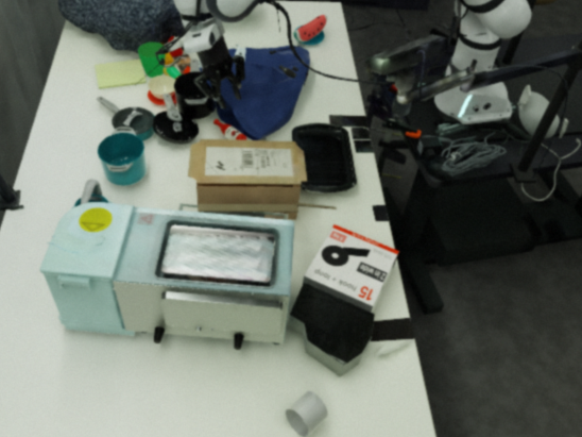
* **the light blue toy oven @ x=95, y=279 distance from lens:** 1.08 meters
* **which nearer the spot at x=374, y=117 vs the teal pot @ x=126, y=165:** the teal pot @ x=126, y=165
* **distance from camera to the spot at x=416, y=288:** 2.25 meters
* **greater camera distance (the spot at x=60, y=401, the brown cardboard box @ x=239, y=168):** the brown cardboard box @ x=239, y=168
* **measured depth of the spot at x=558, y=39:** 2.14 meters
